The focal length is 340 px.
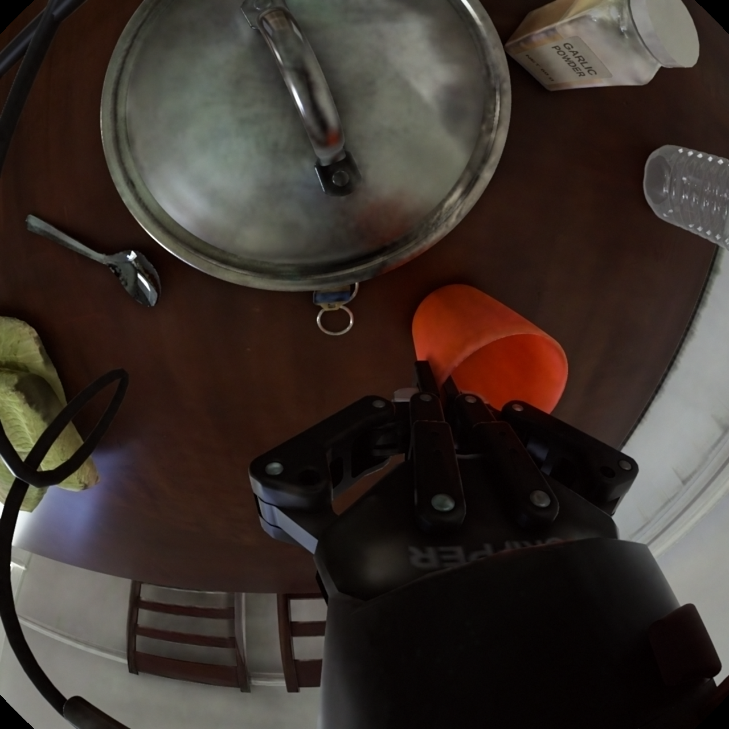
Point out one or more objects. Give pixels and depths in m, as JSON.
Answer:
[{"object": "chair", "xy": [186, 667], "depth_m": 0.627}, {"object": "spoon", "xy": [134, 266], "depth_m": 0.170}, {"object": "spice jar", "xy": [564, 57], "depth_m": 0.096}]

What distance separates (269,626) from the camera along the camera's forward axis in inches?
33.45

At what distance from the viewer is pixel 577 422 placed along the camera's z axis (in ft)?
1.054

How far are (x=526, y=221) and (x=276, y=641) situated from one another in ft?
4.015

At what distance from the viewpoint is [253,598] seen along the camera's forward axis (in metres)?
0.926

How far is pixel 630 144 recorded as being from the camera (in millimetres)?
156

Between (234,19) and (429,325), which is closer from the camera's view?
(234,19)

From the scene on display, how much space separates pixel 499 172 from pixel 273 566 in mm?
531

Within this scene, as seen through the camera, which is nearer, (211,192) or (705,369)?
(211,192)

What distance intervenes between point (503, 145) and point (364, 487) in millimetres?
308

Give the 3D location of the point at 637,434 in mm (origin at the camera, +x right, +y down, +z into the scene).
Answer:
(379, 97, 356)

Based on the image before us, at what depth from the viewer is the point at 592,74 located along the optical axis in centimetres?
9.4

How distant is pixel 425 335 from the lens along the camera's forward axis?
18.0 centimetres

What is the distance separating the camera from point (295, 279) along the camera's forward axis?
0.159 m

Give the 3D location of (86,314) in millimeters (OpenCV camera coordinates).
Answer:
(-197, -35, 182)

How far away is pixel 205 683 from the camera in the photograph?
0.607m

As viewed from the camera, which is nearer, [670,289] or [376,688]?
[376,688]

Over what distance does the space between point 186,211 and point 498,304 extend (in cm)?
16.2
